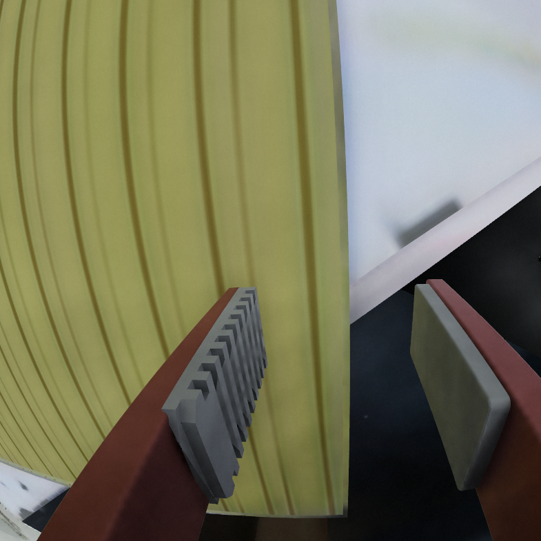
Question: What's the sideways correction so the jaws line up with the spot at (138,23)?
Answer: 6.0cm to the left

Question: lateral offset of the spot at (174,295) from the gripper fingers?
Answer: 5.2cm to the left

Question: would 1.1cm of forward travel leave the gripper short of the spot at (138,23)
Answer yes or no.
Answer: yes

